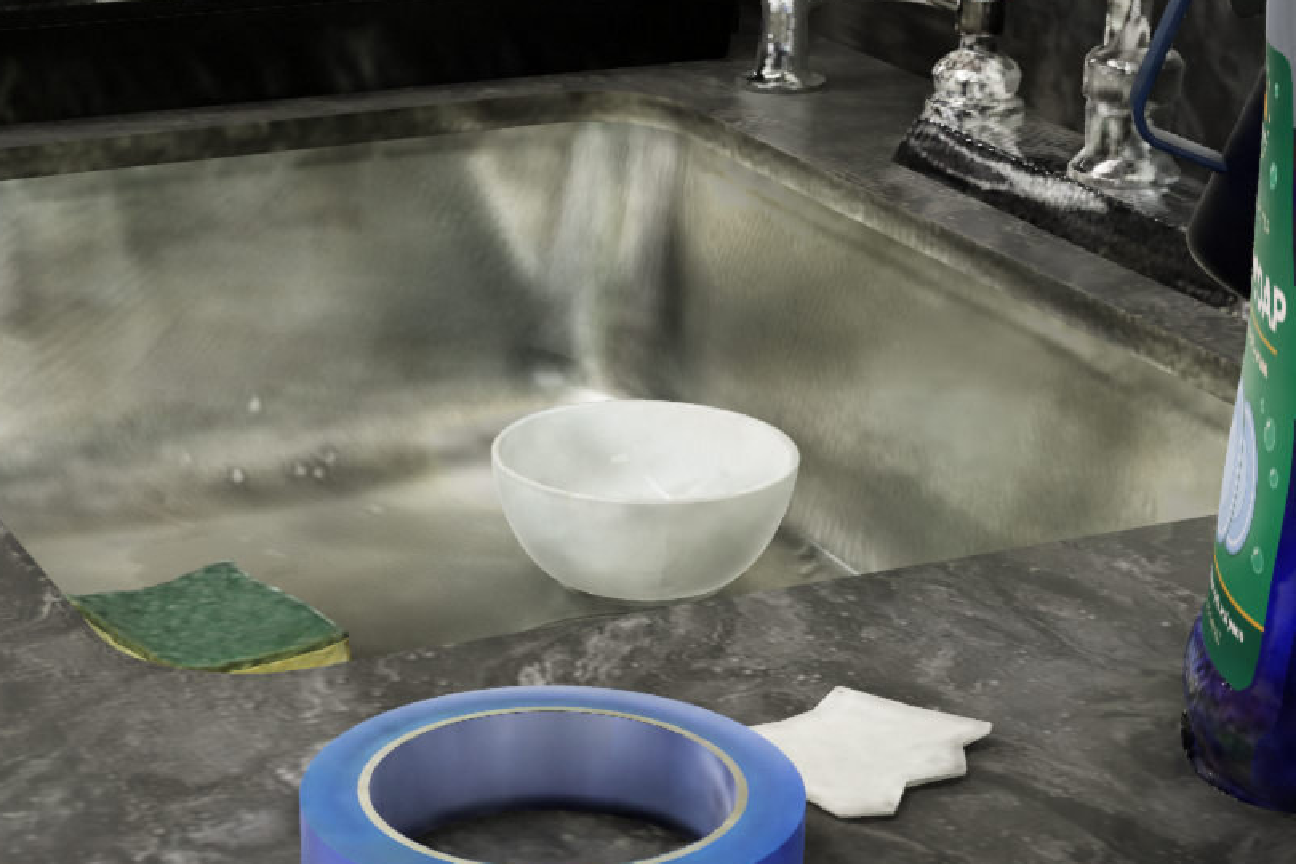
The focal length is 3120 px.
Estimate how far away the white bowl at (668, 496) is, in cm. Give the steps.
True size: about 10.9 cm
Edge pixels: (501, 503), (788, 503)
Size in the image = 788 - 501 = 287 px
Distance from the camera = focal length * true size / size in the image = 3120 * 10.9 / 287 = 118.5 cm
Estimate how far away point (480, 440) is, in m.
1.348
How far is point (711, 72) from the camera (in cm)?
135.4
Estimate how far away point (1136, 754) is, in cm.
72.3
